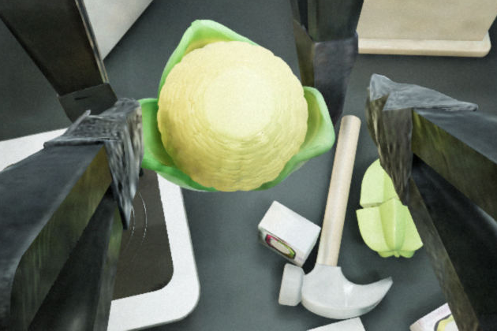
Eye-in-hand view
From the end effector fingertips to the white sushi slice at column 289, row 238 it is twenty-nine centimetres.
The side of the gripper that the toy hammer at column 318, row 285 is on is the right.
The distance between the lens and the toy hammer at column 318, row 285 is forty-two centimetres.
With respect to the fingers, the spot at pixel column 390, row 257 is located on the right.
